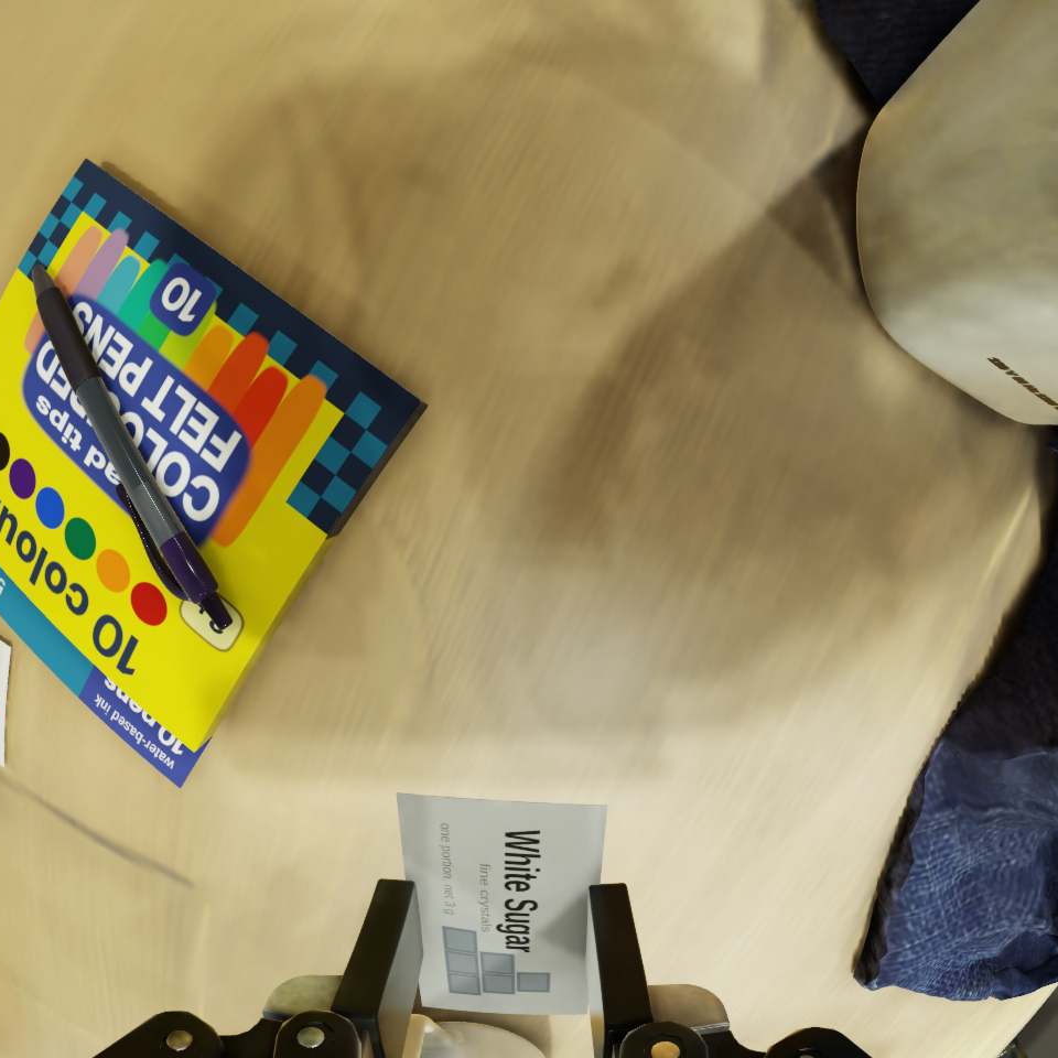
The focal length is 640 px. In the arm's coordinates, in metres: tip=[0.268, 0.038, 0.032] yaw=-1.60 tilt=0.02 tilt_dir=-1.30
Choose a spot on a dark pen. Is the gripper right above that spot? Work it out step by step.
Dark pen: at (143, 495)
Where the gripper would land: (511, 733)
Gap right in the picture ≈ -0.107 m
Gap up in the picture ≈ 0.081 m
Picture right, in the arm's axes = (cos(yaw), sin(yaw)) = (cos(-1.60), sin(-1.60)) = (-0.029, -1.000)
Picture up, in the arm's axes = (-sin(yaw), cos(yaw)) = (1.000, -0.029)
Move = gap right × picture right + gap up × picture up = -0.107 × (-0.029, -1.000) + 0.081 × (1.000, -0.029) = (0.084, 0.105) m
New position = tip + move = (0.268, 0.038) + (0.084, 0.105) = (0.352, 0.143) m
Length of the move = √(0.084² + 0.105²) = 0.134 m
Lined up (within 0.02 m)? 0.134 ≥ 0.02, so no
